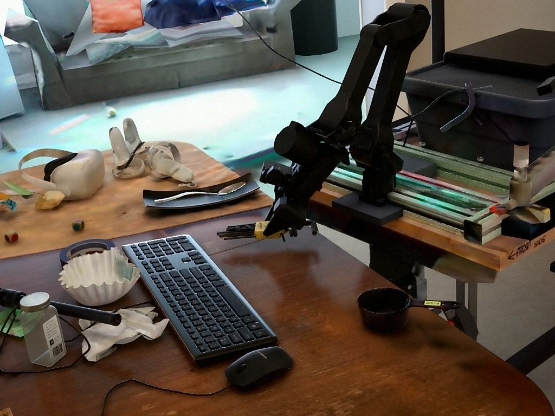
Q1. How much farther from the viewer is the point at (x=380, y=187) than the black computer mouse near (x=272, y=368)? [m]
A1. 0.42

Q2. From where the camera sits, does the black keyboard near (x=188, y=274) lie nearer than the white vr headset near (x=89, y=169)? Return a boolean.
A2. true

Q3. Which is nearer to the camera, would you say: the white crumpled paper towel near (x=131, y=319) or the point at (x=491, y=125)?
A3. white crumpled paper towel near (x=131, y=319)

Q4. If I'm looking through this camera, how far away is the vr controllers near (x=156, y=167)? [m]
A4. 1.84

